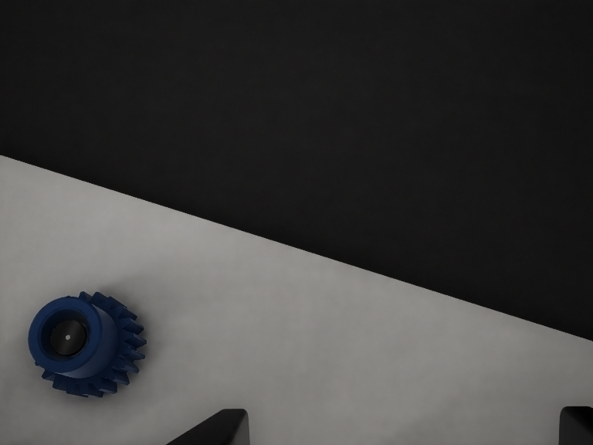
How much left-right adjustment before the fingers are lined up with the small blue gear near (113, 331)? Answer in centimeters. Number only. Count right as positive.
-6

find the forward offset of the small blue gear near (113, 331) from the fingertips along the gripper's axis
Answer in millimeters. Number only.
32

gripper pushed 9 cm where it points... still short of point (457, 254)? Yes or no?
no

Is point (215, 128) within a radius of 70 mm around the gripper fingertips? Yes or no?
no

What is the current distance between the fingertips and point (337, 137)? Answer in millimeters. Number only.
89

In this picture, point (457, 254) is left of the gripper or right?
right

